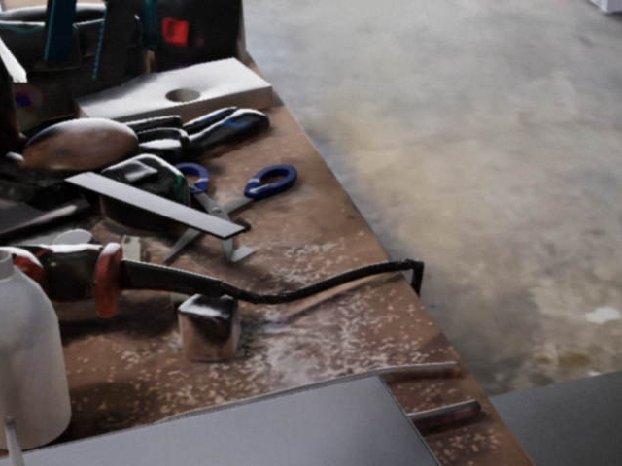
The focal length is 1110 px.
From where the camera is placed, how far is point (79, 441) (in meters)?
0.467

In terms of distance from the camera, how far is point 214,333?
0.649m

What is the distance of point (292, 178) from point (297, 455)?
0.428 m

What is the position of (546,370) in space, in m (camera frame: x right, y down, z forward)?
(0.419, 0.244, 1.969)

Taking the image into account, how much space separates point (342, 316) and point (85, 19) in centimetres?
49.5

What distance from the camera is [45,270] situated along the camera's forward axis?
2.190ft

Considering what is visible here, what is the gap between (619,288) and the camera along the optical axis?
219.9 centimetres

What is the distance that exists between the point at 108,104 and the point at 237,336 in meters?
0.379

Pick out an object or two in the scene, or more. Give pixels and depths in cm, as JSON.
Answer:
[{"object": "brown oval disc", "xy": [70, 138], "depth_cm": 84.3}, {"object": "dark rounded block", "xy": [202, 316], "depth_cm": 64.8}, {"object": "blue handled scissors", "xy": [255, 194], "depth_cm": 83.9}, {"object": "flat metal ruler", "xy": [129, 194], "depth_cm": 76.3}, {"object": "white squeeze bottle", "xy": [2, 348], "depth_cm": 56.1}]

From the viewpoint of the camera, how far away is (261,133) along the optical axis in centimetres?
96.3

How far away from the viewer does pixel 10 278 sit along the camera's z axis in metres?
0.564

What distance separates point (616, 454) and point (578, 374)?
0.822 metres

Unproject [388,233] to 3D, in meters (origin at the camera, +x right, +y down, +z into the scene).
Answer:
(0.170, 0.001, 2.441)

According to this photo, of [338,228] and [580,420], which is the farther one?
[580,420]

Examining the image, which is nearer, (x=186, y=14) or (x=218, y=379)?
(x=218, y=379)

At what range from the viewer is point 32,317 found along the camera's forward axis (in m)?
0.566

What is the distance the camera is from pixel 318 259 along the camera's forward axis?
76.3 centimetres

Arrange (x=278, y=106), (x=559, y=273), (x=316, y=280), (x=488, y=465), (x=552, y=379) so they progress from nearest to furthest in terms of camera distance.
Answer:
(x=488, y=465)
(x=316, y=280)
(x=278, y=106)
(x=552, y=379)
(x=559, y=273)
